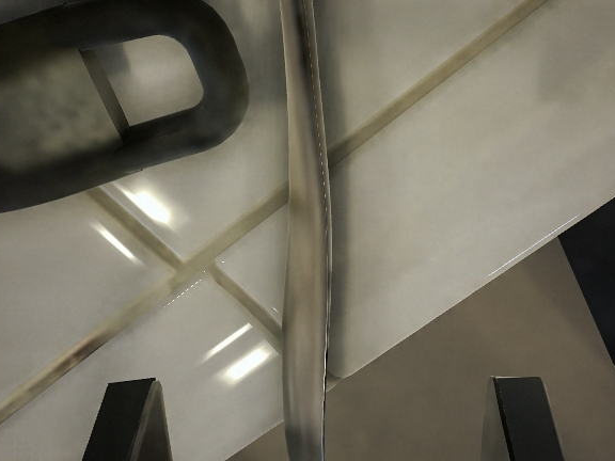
The scene depth at the dark utensil at 53,124 is 133 millimetres.
From the viewpoint of this photo, pixel 415,41 is 150 millimetres away.
The estimated depth of pixel 458,386 from the camera is 1368 millimetres.
Pixel 567,11 has a depth from the camera of 147 millimetres.
Pixel 281,175 and pixel 482,419 differ in depth, and the closer of them is pixel 281,175.
